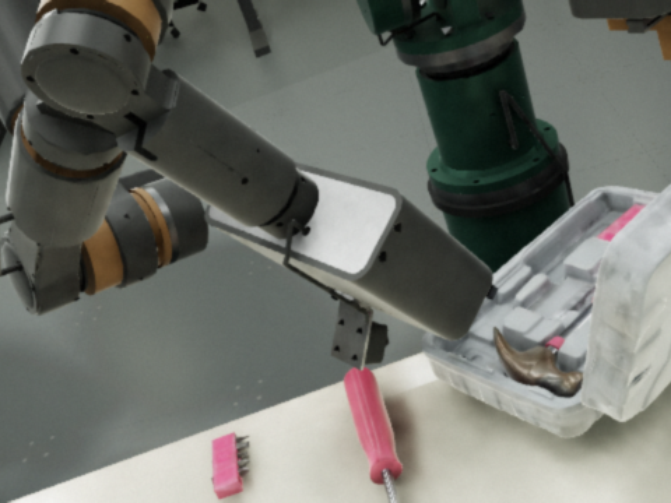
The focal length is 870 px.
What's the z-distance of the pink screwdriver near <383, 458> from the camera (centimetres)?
Roughly 49.1 centimeters
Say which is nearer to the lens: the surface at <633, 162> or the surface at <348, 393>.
The surface at <348, 393>
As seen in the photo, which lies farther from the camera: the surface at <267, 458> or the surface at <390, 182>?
The surface at <390, 182>
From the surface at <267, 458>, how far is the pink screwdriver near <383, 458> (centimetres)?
Roughly 9.3 centimeters
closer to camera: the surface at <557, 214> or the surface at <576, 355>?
The surface at <576, 355>
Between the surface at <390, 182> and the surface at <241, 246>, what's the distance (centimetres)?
Roughly 45.1 centimeters
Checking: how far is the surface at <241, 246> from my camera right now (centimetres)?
Roughly 237.8 centimeters
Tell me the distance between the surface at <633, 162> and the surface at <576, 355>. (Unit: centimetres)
Roughly 172.7 centimeters
